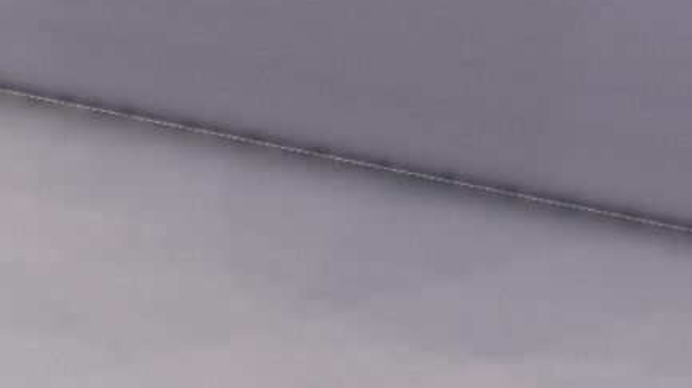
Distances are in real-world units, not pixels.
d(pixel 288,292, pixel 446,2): 54 mm
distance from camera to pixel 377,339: 203 mm
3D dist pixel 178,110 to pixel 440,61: 50 mm
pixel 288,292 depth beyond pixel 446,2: 27 mm
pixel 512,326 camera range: 203 mm
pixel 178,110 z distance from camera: 220 mm
